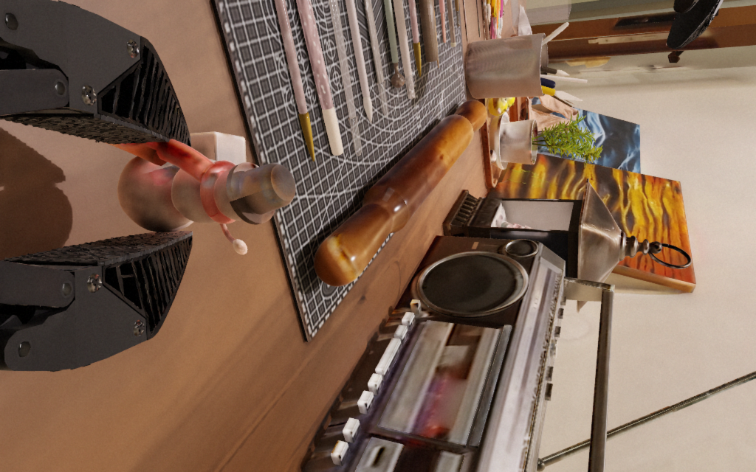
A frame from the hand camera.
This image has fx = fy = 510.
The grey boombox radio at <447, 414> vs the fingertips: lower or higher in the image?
In the image, the grey boombox radio at <447, 414> appears lower than the fingertips.
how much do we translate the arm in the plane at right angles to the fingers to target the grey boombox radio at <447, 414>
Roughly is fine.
Approximately 4 inches to the right and 6 inches down.
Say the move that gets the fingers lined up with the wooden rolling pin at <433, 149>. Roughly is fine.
Correction is 4 inches to the right and 2 inches up.
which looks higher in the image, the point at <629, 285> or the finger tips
In the image, the finger tips appear higher than the point at <629, 285>.
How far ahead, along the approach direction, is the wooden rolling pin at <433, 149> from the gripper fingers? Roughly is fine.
Estimated 12 inches.
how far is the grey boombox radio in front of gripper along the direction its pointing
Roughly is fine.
The grey boombox radio: 7 inches.
